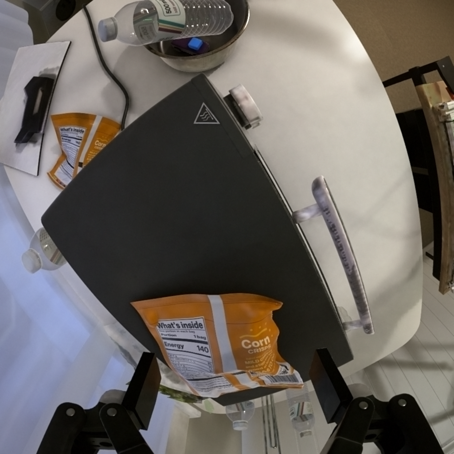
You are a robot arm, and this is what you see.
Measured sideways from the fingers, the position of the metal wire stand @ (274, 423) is 9.7 centimeters right.
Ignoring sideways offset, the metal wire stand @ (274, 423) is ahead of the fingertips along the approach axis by 15.5 centimeters.
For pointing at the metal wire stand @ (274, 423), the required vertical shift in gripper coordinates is down.
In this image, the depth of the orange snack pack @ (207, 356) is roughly 17.1 centimeters.
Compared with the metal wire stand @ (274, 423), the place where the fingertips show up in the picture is higher.
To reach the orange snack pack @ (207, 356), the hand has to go left.
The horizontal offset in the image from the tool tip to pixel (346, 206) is 21.1 centimeters right.
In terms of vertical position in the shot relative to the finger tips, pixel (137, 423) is further down.
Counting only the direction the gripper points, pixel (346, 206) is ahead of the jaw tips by 26.8 centimeters.
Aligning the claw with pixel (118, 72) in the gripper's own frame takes 19.4 centimeters left and 30.0 centimeters up.
